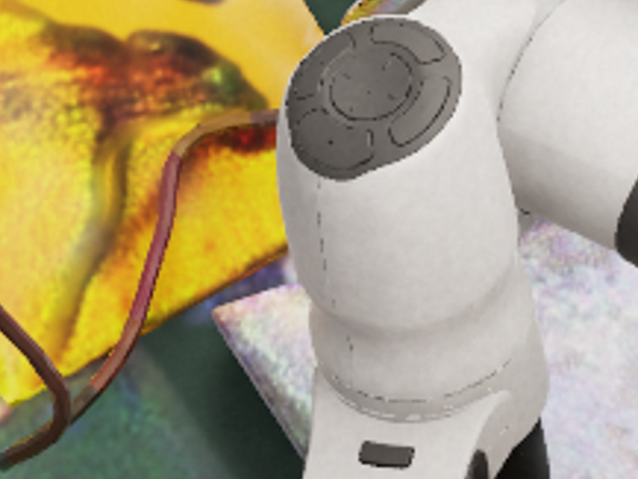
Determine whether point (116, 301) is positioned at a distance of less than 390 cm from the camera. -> Yes.
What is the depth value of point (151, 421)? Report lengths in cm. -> 287
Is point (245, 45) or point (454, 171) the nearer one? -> point (454, 171)
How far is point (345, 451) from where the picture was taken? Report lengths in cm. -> 260
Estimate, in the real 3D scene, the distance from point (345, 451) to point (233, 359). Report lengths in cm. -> 28
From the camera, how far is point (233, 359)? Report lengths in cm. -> 288
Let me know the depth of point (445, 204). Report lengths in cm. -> 252
